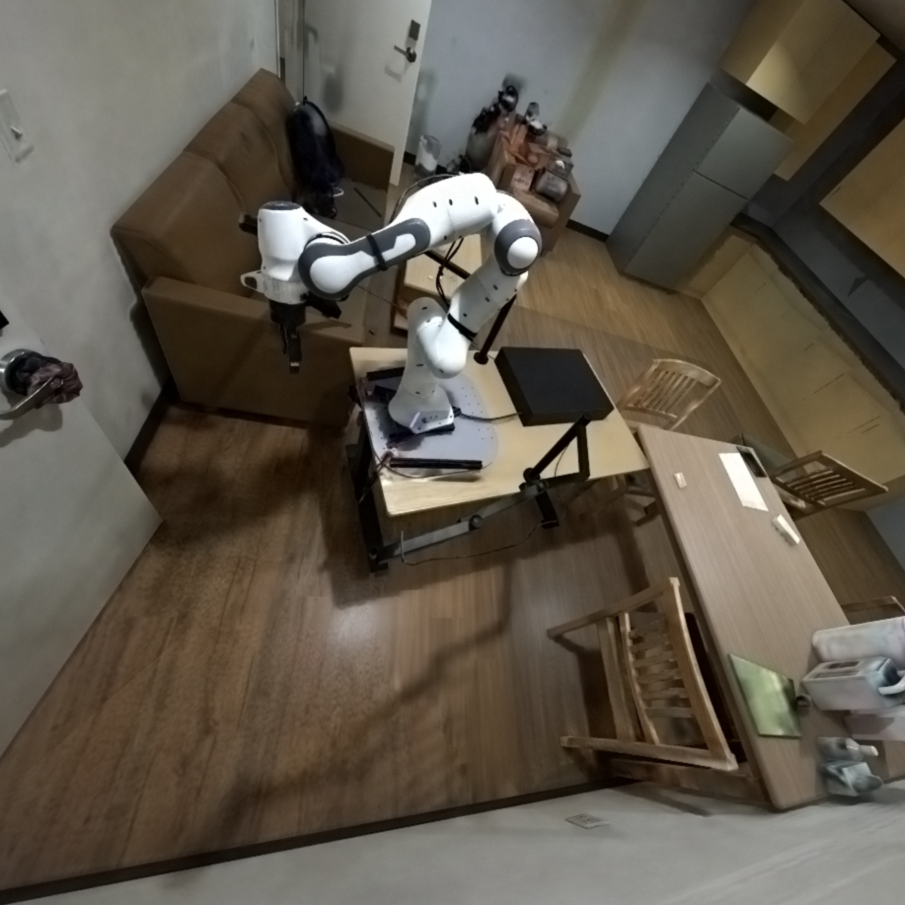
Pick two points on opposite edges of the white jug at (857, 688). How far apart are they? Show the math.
Actual size ~ 16.2 cm
Edges: (857, 659), (858, 709)
Size in the image = sqrt((858 - 857)**2 + (709 - 659)**2) = 50 px
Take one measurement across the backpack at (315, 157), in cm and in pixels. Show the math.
Actual size ~ 25.8 cm
Edges: (295, 165), (335, 151)
Size in the image = sqrt((335 - 295)**2 + (165 - 151)**2) = 42 px
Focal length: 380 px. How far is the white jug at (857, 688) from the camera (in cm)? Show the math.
Depth = focal length * actual size / size in the image = 380 * 16.2 / 50 = 123.1 cm
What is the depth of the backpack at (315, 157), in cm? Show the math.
Depth = focal length * actual size / size in the image = 380 * 25.8 / 42 = 233.4 cm
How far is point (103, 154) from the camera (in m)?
1.15
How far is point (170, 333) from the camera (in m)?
1.42
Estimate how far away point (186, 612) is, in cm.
141.5
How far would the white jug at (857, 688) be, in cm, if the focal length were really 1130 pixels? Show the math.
Depth = focal length * actual size / size in the image = 1130 * 16.2 / 50 = 366.1 cm
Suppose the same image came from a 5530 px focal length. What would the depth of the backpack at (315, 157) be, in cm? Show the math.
Depth = focal length * actual size / size in the image = 5530 * 25.8 / 42 = 3397.0 cm
